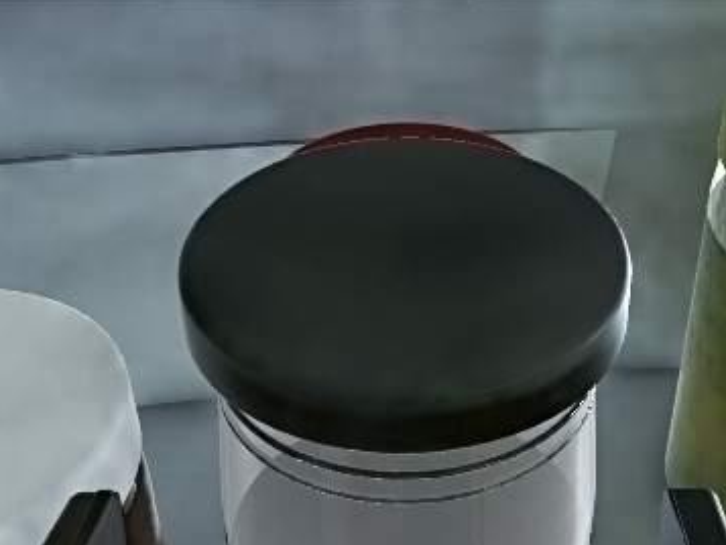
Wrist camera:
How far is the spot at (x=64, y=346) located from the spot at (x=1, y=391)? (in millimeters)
15 millimeters.
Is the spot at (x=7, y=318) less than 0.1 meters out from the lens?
No.
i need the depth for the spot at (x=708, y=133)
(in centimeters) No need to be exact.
36 centimeters.
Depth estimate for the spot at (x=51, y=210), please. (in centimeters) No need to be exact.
36 centimeters.
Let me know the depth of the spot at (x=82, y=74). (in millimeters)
339 millimeters.
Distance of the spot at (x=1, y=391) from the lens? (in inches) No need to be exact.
9 inches.
